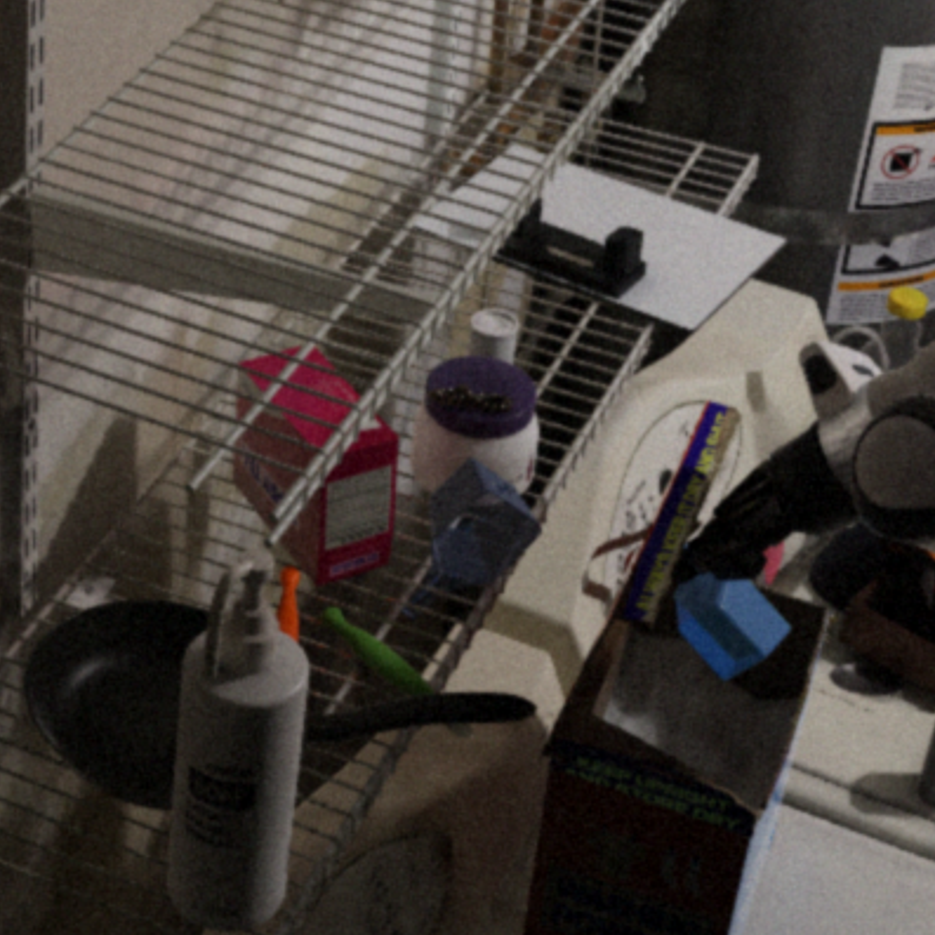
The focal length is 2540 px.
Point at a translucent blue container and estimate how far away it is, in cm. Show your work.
Pixel: (462, 531)
Opposite edges: (428, 572), (513, 487)
Span in the image = √((513 − 428)² + (572 − 487)²) = 120 px
Actual span ≈ 9.5 cm
Depth = focal length × actual span ÷ span in the image = 2540 × 9.5 ÷ 120 = 201.1 cm
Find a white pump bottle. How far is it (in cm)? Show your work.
Pixel: (213, 794)
Opposite edges: (177, 742), (301, 751)
Span in the image = √((301 − 177)² + (751 − 742)²) = 124 px
Actual span ≈ 7.9 cm
Depth = focal length × actual span ÷ span in the image = 2540 × 7.9 ÷ 124 = 161.8 cm
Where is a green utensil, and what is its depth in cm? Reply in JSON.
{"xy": [387, 665], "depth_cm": 187.9}
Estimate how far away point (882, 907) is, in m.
2.14
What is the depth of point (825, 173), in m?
2.86
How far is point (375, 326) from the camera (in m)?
2.63
